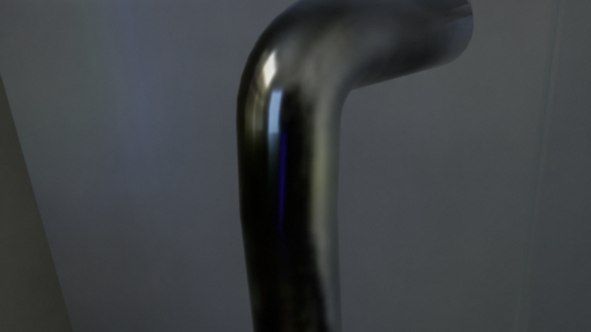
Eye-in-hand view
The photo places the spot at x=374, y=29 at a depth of 98 mm.
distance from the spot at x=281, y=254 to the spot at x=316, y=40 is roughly 39 mm
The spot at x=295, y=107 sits 92 mm from the camera.
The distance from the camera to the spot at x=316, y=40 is 92 mm.
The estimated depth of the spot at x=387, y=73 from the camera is 107 mm.
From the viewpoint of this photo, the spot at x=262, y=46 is 95 mm away.
